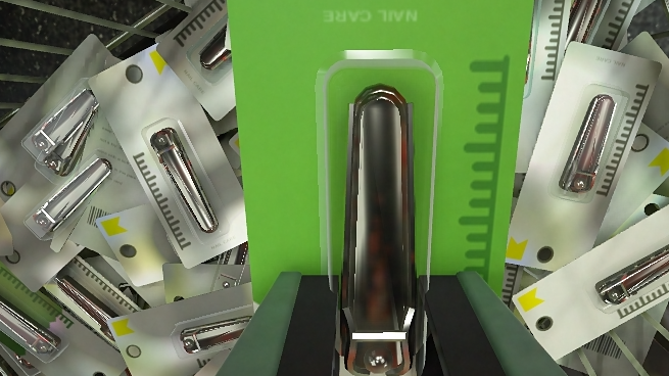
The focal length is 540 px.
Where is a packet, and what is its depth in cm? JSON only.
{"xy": [588, 158], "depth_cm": 28.0}
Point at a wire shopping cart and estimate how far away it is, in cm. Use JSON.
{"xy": [164, 1], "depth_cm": 31.4}
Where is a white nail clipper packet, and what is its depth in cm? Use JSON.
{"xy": [639, 282], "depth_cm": 30.2}
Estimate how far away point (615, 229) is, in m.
0.32
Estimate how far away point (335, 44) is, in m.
0.10
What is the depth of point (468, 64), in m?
0.10
